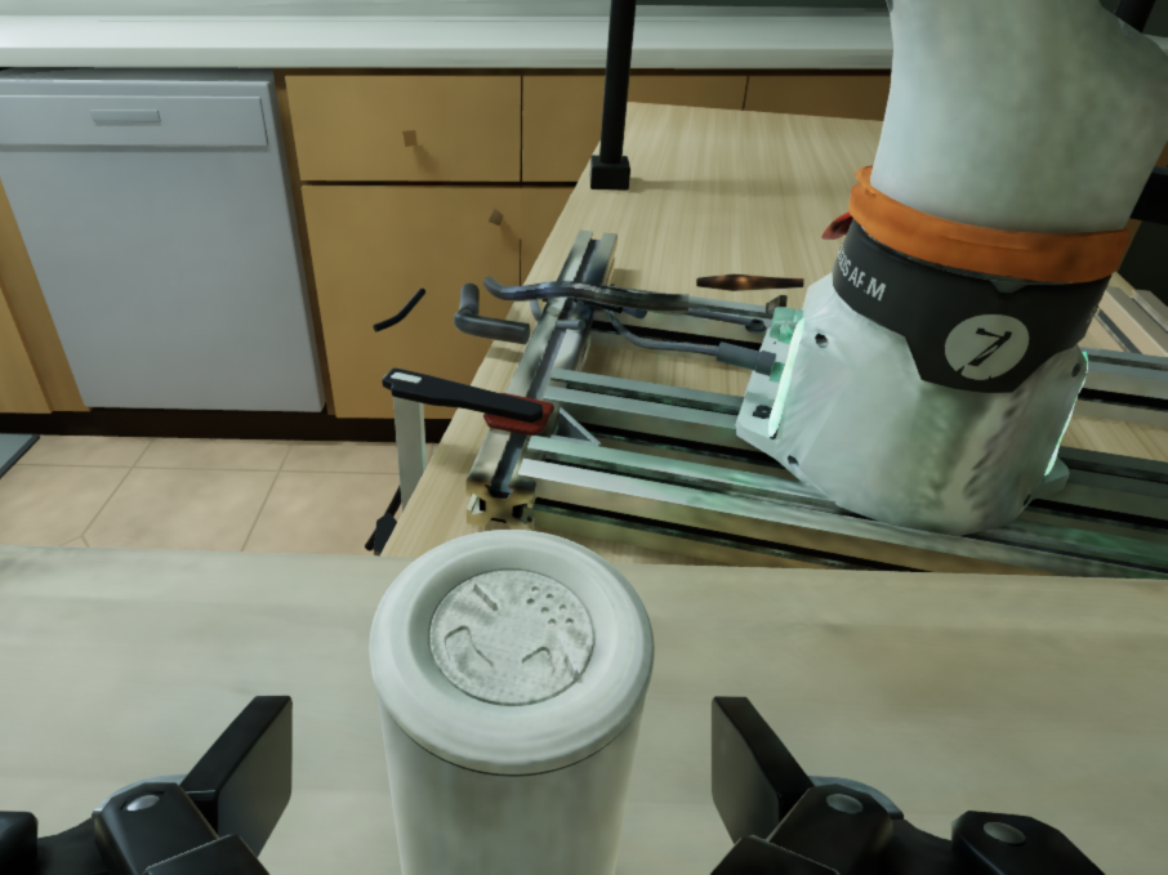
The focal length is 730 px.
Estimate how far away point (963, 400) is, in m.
0.35
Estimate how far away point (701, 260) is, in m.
0.77
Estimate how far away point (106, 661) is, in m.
0.25
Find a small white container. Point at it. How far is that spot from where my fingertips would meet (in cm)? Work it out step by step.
Where the fingertips would meet: at (498, 711), depth ≈ 16.0 cm
Small white container: at (544, 650), depth ≈ 12.7 cm
Forward = object depth − fingertip depth = 12.7 − 16.0 = -3.3 cm
Right of the fingertips ≈ 0.8 cm
Down from the fingertips ≈ -2.6 cm
Straight-line distance = √(forward² + right² + down²) = √((-3.3)² + 0.8² + (-2.6)²) = 4.3 cm
